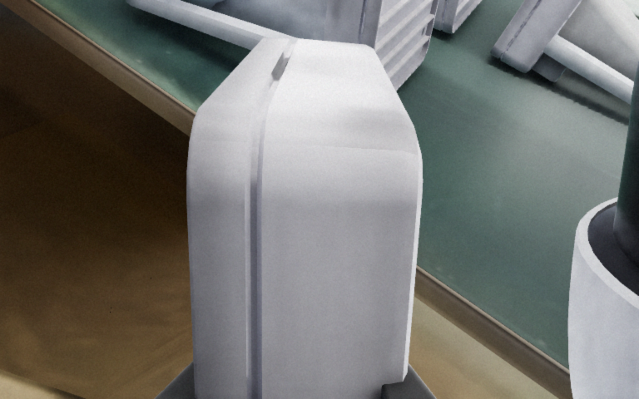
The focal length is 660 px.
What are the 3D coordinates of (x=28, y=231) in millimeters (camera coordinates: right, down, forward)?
(-528, 58, 1199)

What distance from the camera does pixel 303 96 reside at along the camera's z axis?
0.093 m

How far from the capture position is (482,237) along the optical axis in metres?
0.312

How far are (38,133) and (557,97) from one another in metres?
1.219

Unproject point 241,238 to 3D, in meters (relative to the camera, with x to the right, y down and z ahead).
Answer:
(-0.009, 0.005, 0.080)

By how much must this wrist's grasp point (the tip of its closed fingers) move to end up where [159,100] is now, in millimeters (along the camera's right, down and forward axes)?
(-79, -80, 228)

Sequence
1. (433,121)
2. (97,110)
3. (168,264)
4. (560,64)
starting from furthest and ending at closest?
(97,110)
(168,264)
(560,64)
(433,121)

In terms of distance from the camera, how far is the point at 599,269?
0.135 m

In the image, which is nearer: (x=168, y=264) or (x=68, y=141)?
(x=168, y=264)

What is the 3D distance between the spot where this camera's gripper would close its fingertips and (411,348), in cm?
113.8

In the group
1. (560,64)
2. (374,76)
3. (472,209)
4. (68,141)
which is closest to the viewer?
(374,76)

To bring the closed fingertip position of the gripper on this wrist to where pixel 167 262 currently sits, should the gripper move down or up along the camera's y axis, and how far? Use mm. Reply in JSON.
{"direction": "down", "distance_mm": 87}

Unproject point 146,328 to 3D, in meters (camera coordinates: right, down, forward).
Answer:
(-0.292, 0.218, 1.110)

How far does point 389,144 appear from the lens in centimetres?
8.0

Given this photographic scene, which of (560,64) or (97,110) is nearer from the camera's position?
(560,64)

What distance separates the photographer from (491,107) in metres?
0.401

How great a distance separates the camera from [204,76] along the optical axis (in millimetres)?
353

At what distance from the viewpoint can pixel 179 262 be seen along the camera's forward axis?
1.229 meters

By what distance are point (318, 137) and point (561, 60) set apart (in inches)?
15.04

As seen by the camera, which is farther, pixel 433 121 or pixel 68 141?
pixel 68 141

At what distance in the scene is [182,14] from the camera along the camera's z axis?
1.179ft

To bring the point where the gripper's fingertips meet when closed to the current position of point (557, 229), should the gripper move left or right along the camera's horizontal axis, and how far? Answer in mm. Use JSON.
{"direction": "right", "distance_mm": 122}

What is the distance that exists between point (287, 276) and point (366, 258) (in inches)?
0.39

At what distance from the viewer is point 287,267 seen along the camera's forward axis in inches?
3.19

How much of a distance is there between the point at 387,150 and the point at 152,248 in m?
1.207

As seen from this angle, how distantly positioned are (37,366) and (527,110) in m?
0.886

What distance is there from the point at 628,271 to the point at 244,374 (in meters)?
0.087
